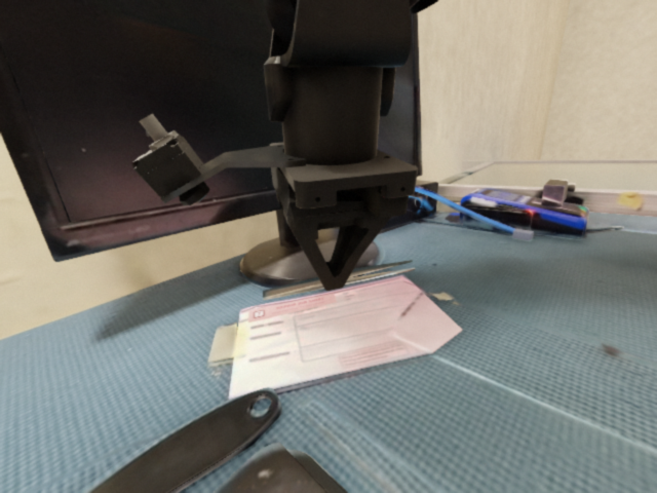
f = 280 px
Prompt: the spot at pixel (x=86, y=253) further than 40 centimeters from cam
Answer yes or no.
Response: No.

Prompt: closer one? the pink paper slip at (x=322, y=346) / the blue electronic gadget at (x=566, y=215)
Response: The pink paper slip.

Prompt: distance camera the spot at pixel (x=308, y=343)
Response: 20.0 centimeters.

Prompt: I want to know how far the spot at pixel (x=219, y=151) is from the camera.
Response: 24.7 centimeters.

Prompt: How far from the camera would you say the metal tweezers at (x=278, y=292) is?
Response: 21.2 centimeters.

Prompt: closer one? the black plastic scraper at (x=188, y=441) / the blue cable at (x=520, y=233)
Response: The black plastic scraper.

Prompt: I want to know how far the spot at pixel (x=267, y=287) is from the camera.
Response: 28.6 centimeters.

Prompt: ok so the spot at pixel (x=274, y=112) and the spot at pixel (x=145, y=115), which one is further away from the camera in this shot
Response: The spot at pixel (x=145, y=115).

